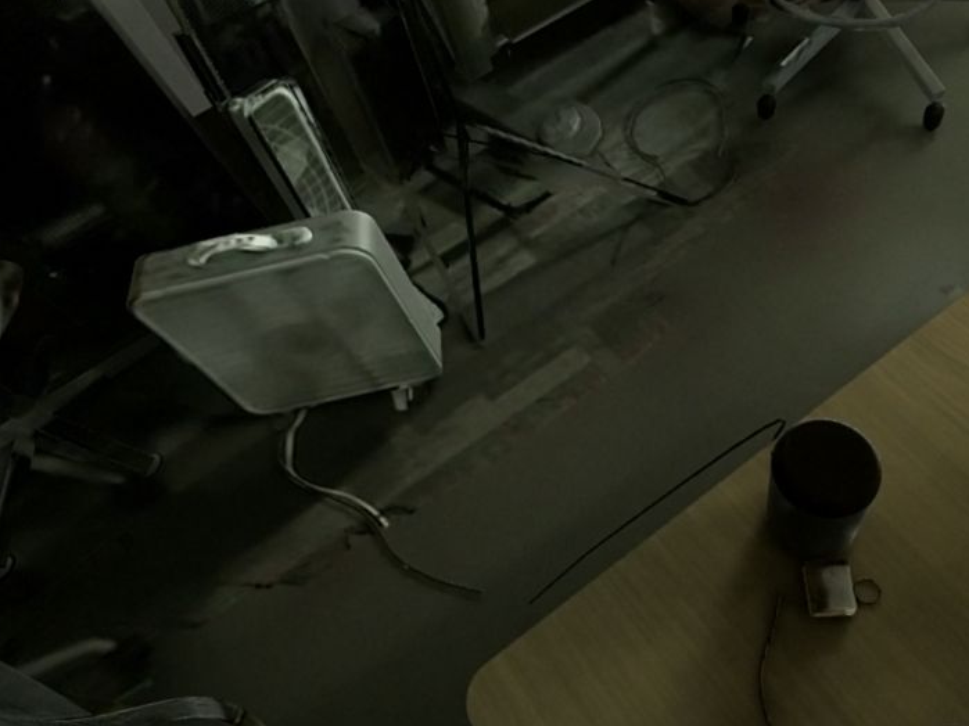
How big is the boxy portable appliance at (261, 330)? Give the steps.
Actual span: about 53.5 cm
Edges: (172, 350), (419, 297)
Apparent span = sqrt((419 - 172)^2 + (350 - 297)^2) = 253 px
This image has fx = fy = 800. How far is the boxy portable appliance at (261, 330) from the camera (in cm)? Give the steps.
Distance from the camera = focal length * actual span / apparent span = 800 * 53.5 / 253 = 169.2 cm
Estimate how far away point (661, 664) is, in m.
0.842
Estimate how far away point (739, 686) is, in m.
0.818
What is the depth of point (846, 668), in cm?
81.0
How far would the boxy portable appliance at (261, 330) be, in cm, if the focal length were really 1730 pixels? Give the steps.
Distance from the camera = focal length * actual span / apparent span = 1730 * 53.5 / 253 = 365.8 cm
